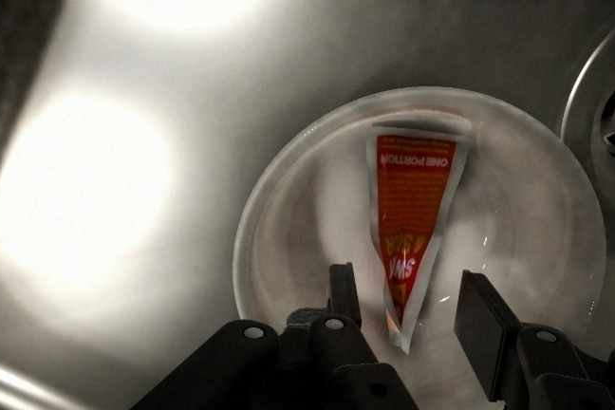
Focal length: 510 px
how should u move the fingers to reach the red orange sauce packet at <404, 182> (side, height, depth)
Measure in cm. right by 0, up by 3 and forward by 3
how should u move the fingers to reach point <98, 404> (side, height, depth)
Measure in cm. left by 13, down by 8 and forward by 4
how should u move the fingers to reach point <59, 1> (side, height, depth)
Measure in cm. left by 12, up by 9 and forward by 5
